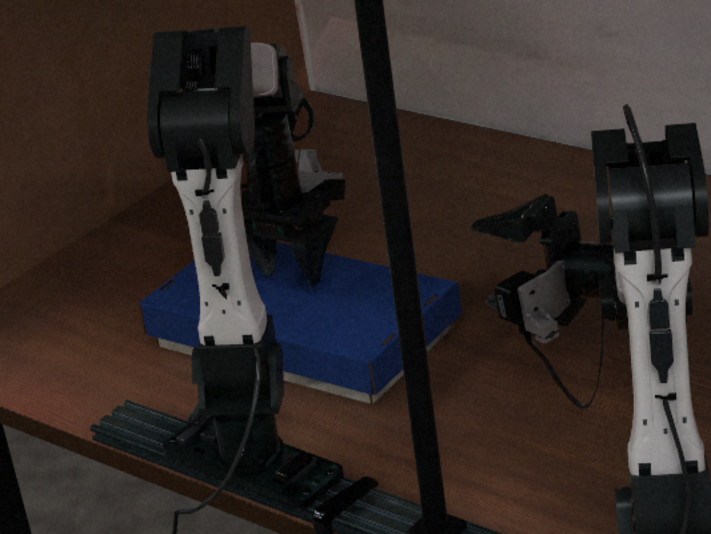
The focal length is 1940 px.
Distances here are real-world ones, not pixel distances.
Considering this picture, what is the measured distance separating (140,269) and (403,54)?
0.517m

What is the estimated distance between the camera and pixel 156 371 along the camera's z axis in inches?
87.55

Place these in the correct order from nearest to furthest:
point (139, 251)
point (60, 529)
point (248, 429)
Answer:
point (248, 429) → point (139, 251) → point (60, 529)

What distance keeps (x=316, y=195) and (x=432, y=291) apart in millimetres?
170

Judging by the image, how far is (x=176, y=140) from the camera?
182.4 centimetres

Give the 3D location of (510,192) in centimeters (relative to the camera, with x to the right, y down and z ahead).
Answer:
(19.9, -9.5, 248.9)

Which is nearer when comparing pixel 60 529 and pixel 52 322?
pixel 52 322

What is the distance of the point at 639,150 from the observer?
1.583 m

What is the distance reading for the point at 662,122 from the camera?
246.9 cm

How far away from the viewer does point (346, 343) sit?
210.6 cm

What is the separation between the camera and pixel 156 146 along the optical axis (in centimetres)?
183.1

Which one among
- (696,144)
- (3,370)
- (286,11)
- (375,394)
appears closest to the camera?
(696,144)

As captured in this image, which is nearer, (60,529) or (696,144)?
(696,144)

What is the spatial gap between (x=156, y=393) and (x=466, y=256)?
429 mm

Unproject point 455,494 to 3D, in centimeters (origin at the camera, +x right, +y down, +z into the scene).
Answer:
(10.1, 22.9, 194.9)

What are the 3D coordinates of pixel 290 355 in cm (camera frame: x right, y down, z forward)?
(-7.2, 9.8, 213.5)

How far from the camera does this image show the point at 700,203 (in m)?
1.594

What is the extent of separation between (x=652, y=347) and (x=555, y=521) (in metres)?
0.333

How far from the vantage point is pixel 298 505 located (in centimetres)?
192.8

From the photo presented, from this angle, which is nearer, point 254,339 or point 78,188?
point 254,339

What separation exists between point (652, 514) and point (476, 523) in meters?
0.291

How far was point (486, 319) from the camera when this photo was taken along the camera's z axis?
2.230m

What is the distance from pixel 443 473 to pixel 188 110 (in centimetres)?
46.5
